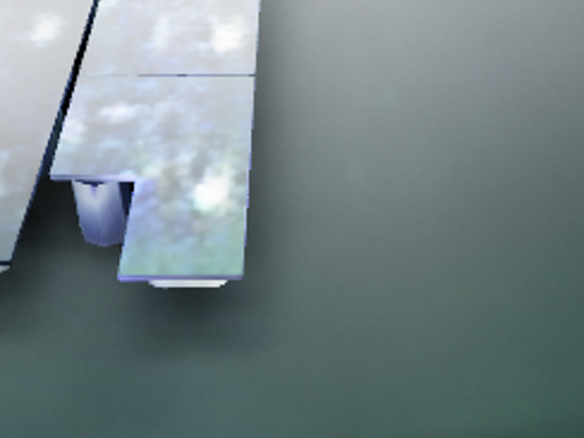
depth of the point at column 546, row 68
Measure in inches. Roughly is fine. Tell me briefly.
7 inches.
The point at column 546, row 68 is how far from the point at column 348, row 295 (inches)? Roughly is fine. Answer in a sentence.
My estimate is 3 inches.
The point at column 192, row 398 — depth (inches)? Roughly is fine. Tell me briefly.
Maybe 5 inches.
More than 2.8 inches between the camera and the point at column 199, row 94?
yes
